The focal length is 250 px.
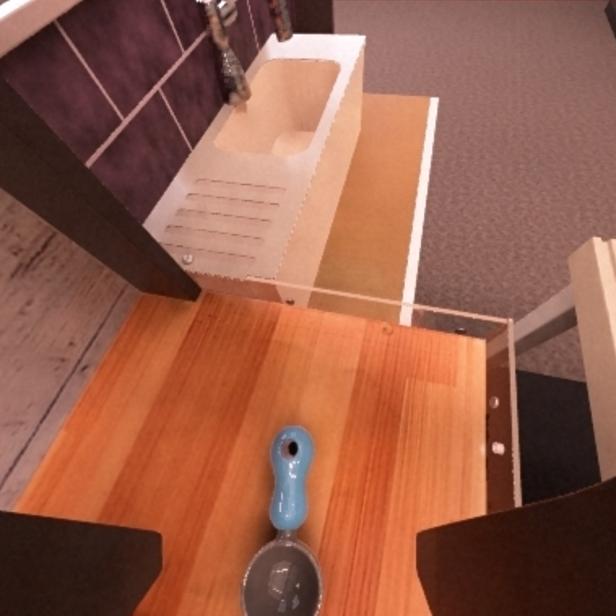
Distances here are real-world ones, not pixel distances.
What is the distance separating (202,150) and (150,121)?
47 mm

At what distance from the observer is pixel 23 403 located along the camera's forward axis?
0.16m

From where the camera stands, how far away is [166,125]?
9.34 inches

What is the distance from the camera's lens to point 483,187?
0.89 meters

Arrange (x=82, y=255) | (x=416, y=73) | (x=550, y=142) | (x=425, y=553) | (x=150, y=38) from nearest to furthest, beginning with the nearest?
(x=425, y=553) < (x=82, y=255) < (x=150, y=38) < (x=550, y=142) < (x=416, y=73)

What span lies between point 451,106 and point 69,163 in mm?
1480

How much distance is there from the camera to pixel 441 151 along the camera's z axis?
3.313 ft

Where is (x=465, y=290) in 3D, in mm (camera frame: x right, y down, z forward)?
(468, -38, 700)

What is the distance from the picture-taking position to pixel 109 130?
196 mm

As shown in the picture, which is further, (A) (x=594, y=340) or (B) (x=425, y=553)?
(A) (x=594, y=340)

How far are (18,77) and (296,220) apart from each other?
5.85 inches

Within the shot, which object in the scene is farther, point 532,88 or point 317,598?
point 532,88

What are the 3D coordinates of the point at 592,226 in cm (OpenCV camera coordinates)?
(90.5, -24.1, 74.2)

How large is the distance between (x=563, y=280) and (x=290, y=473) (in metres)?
0.94

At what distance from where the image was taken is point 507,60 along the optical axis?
1.27 metres

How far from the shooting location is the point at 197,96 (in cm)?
26.5

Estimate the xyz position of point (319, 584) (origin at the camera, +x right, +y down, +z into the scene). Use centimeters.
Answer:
(0.6, 12.2, 9.7)

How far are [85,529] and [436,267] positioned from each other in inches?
33.33

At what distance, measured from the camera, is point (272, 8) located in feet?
0.77

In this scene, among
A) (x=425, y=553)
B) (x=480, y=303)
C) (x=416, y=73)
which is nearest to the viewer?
(x=425, y=553)

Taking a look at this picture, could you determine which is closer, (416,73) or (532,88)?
(532,88)

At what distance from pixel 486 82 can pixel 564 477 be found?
158.6cm

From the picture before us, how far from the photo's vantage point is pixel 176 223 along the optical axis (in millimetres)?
220
